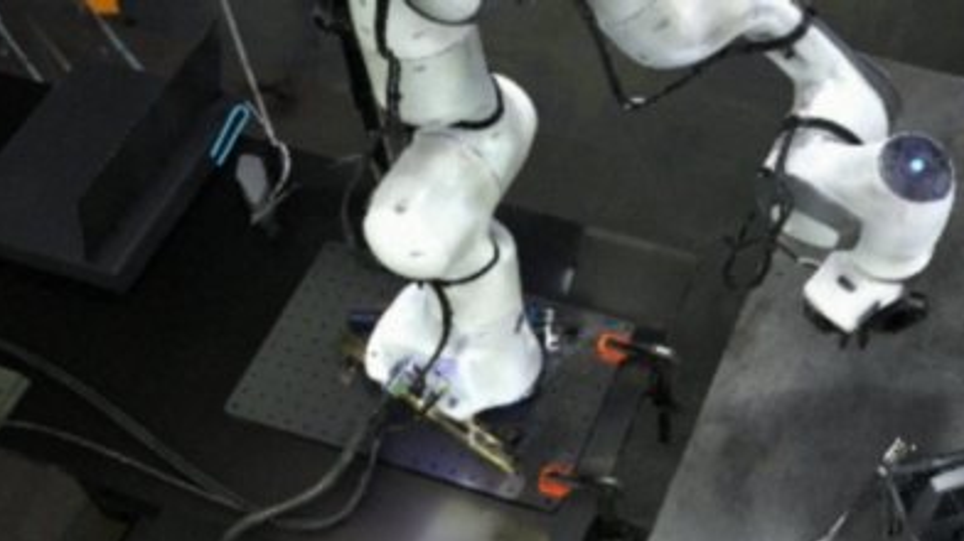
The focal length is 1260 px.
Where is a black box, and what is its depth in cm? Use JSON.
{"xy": [52, 190], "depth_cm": 175.5}
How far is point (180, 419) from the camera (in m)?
1.63
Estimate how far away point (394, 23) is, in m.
1.10
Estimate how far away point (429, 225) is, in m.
1.24
